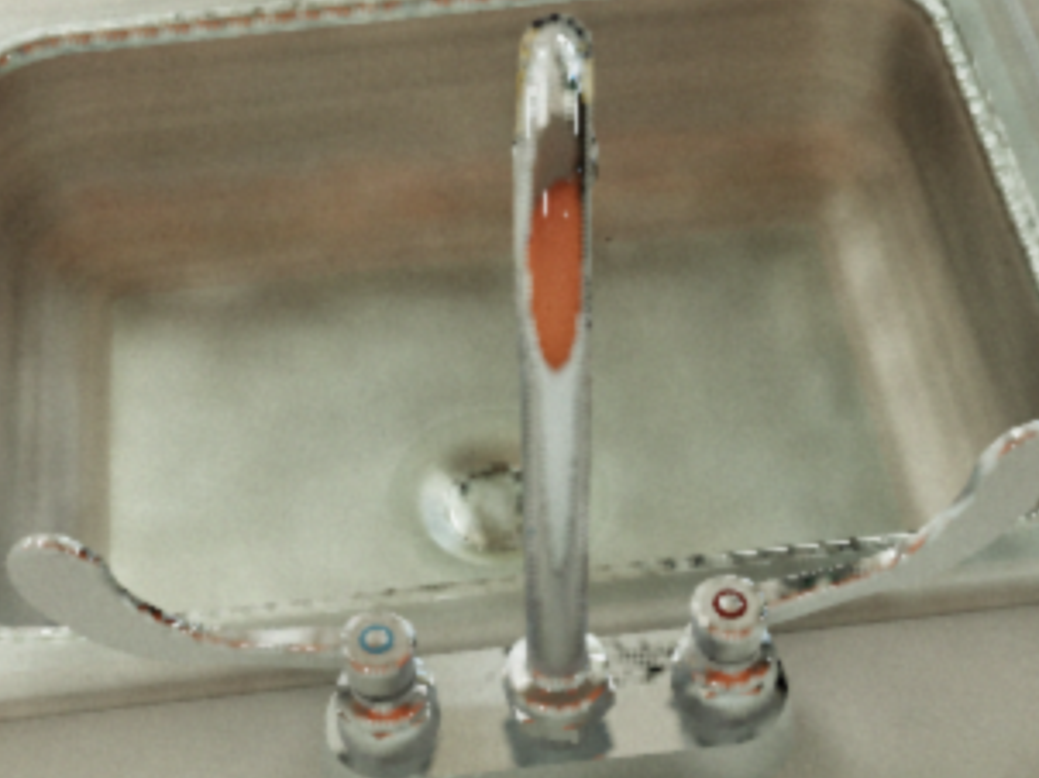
From this photo, how wide is the faucet spout? around 1.8 centimeters
Now determine: the faucet spout or the faucet handle at (744, 617), which is farther from the camera? the faucet handle
